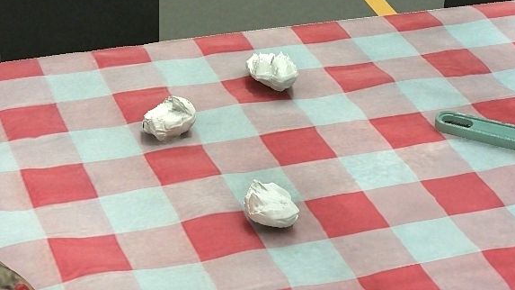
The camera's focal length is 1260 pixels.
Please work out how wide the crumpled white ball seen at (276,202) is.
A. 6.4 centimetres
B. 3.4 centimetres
B. 3.4 centimetres
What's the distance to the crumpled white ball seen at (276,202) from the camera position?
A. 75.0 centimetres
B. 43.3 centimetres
A. 75.0 centimetres
